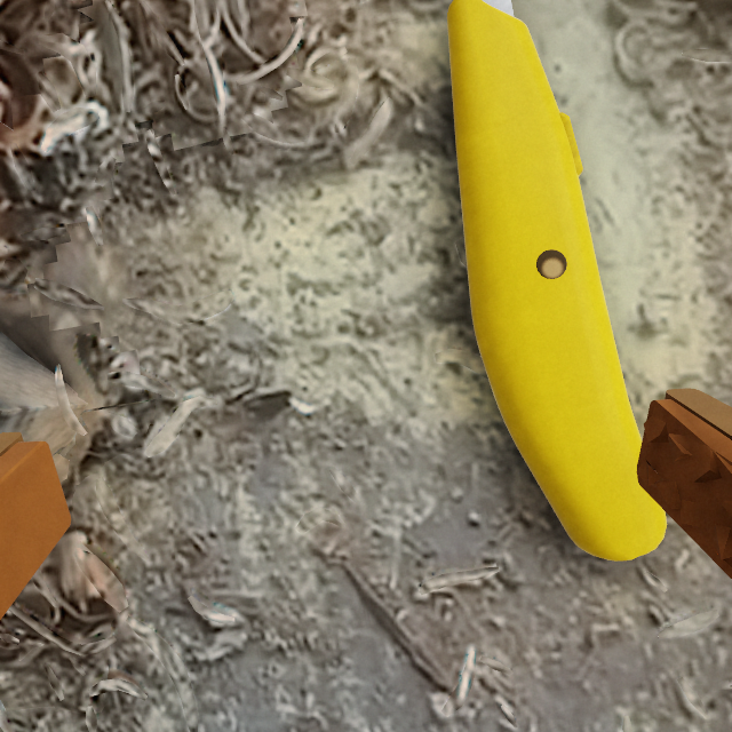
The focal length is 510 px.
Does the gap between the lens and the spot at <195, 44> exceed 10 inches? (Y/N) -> N.
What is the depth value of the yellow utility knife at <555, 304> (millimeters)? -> 118 millimeters from the camera.
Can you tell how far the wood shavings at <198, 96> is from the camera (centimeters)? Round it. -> Roughly 14 centimeters.
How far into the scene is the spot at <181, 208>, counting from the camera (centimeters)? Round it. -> Around 15 centimeters.
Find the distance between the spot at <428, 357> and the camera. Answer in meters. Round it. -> Maybe 0.14 meters.
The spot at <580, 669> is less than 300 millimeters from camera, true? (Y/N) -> Y.
